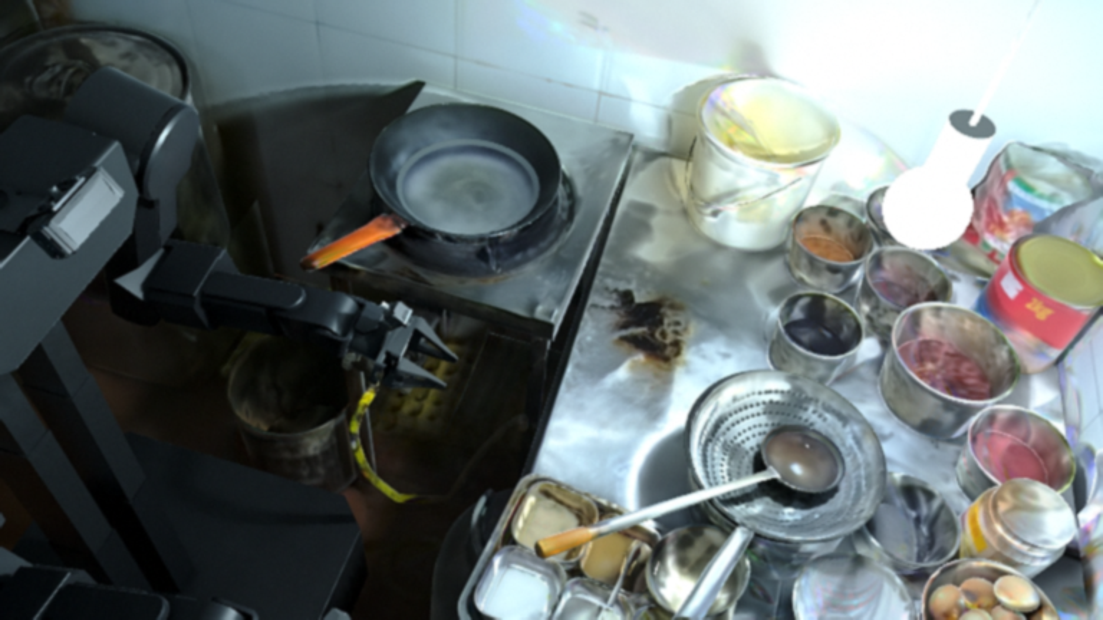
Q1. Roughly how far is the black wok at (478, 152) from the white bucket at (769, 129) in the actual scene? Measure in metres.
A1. 0.55 metres.

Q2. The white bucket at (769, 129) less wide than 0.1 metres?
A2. Nope.

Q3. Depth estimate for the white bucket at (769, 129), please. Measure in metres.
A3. 1.73 metres.

